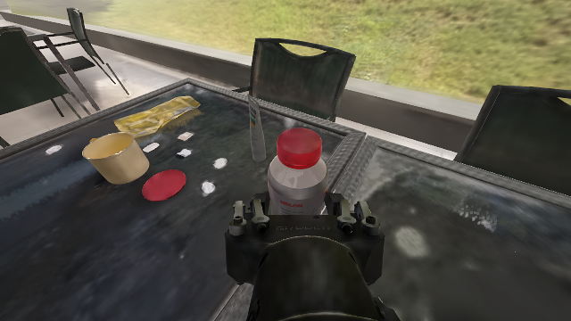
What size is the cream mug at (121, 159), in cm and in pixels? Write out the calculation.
True size ≈ 12.1 cm
Endpoints: (99, 137), (139, 177)
Size in the image = sqrt((139 - 99)^2 + (177 - 137)^2) = 57 px
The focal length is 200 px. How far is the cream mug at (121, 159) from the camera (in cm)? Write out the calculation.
Distance = focal length * true size / size in the image = 200 * 12.1 / 57 = 42.5 cm
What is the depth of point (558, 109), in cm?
47.7
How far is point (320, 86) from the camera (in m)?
0.817
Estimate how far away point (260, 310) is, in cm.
6.1
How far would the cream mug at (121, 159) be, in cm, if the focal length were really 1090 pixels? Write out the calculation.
Distance = focal length * true size / size in the image = 1090 * 12.1 / 57 = 231.4 cm
